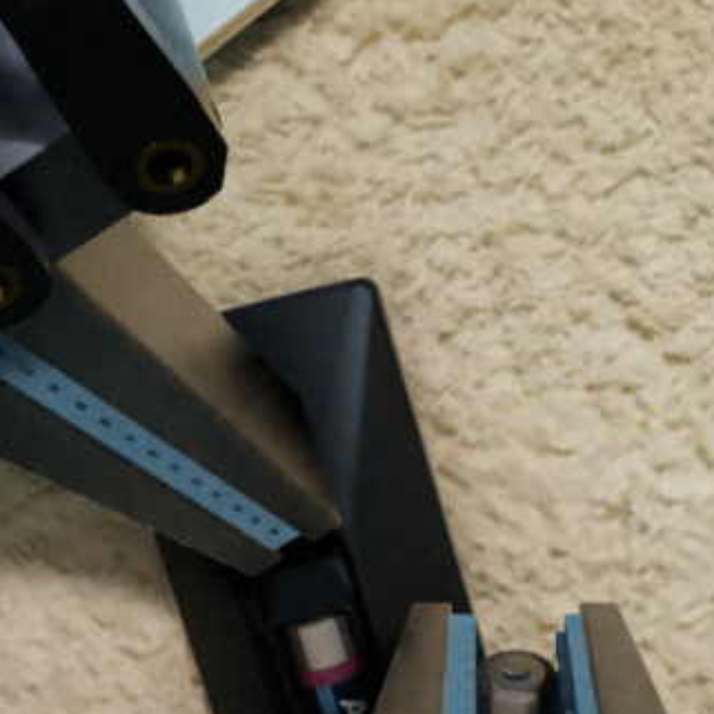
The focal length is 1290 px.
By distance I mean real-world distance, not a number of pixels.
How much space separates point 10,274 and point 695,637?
12.7 cm

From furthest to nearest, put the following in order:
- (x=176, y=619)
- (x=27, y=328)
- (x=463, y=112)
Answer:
(x=176, y=619) → (x=463, y=112) → (x=27, y=328)

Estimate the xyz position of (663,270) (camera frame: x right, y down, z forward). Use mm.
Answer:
(46, -13, 190)

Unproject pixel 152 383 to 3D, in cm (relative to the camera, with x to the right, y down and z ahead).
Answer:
(-2.2, 0.3, 14.3)

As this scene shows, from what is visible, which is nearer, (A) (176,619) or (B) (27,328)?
(B) (27,328)

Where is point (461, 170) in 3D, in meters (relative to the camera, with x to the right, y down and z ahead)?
(0.016, -0.028, 0.193)

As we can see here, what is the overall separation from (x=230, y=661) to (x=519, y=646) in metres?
0.04

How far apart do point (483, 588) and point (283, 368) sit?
0.05m

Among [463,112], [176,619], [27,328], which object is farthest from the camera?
[176,619]

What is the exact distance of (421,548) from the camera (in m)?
0.19

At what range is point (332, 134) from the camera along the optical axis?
0.639 feet

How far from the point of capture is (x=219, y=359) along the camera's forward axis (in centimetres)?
16.1

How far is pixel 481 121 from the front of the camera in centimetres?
19.1

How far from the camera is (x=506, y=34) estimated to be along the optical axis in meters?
0.19

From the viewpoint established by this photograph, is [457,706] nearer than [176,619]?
Yes

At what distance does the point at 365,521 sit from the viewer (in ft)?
0.62

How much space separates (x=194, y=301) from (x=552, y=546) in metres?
0.07

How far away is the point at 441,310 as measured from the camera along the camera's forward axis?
19.7 cm

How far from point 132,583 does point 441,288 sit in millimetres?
69

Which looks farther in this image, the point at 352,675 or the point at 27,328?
the point at 352,675

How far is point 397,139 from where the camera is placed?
193 millimetres

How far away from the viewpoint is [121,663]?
21.5 centimetres

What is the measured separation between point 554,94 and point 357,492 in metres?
0.07
